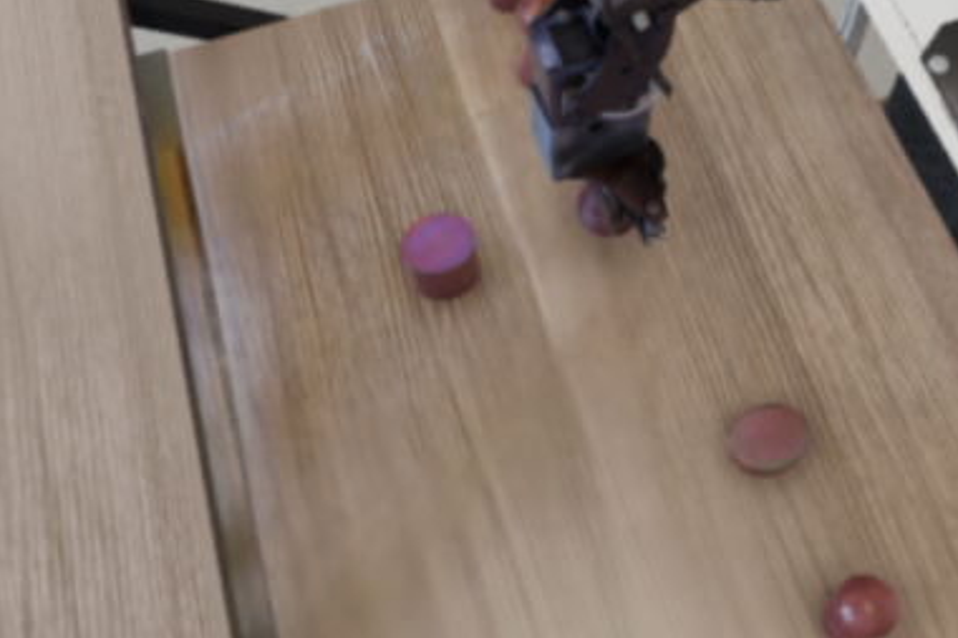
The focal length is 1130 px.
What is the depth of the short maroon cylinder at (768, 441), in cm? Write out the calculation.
Physical size ≈ 4.0 cm
Opposite edges: (728, 441), (808, 441)
Apparent size = 808 − 728 = 80 px
Depth = focal length × physical size ÷ apparent size = 1130 × 4.0 ÷ 80 = 56.5 cm
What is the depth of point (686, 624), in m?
0.55
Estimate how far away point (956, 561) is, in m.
0.56
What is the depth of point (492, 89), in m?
0.70
